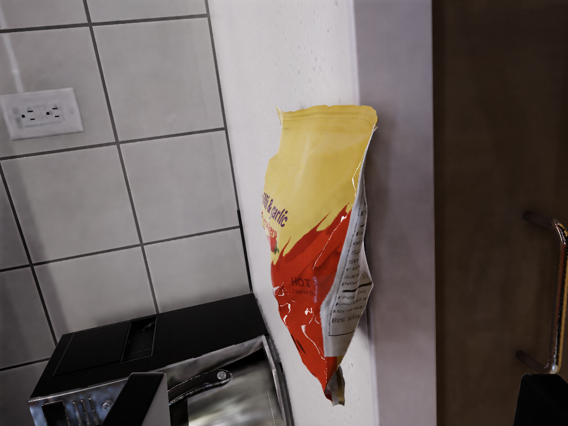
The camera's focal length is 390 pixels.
From where this photo was taken, how far away is the surface at (x=499, y=196) in centimetres? Number only.
23.6

Estimate how far from the lens the surface at (x=510, y=56) is. Measure in centimetres. Number only.
21.5

Quick sanity check: the surface at (x=547, y=133) more than 16 cm out from the camera? Return a boolean.
true

Of the surface at (x=150, y=305) and the surface at (x=316, y=203), which has the smaller depth?
surface at (x=316, y=203)

What's the range from the camera to the surface at (x=492, y=381) in centimetres? Number only.
27.1

How far from the surface at (x=547, y=133) is the surface at (x=316, y=203) in centimetres? Number only.
16.5

Guess how far the surface at (x=463, y=228) is from the lens. Measure in centimetres. Number only.
23.5

What is the Euclidean distance between the surface at (x=463, y=228) and the surface at (x=150, y=305) in centimetres? Number only.
72.3

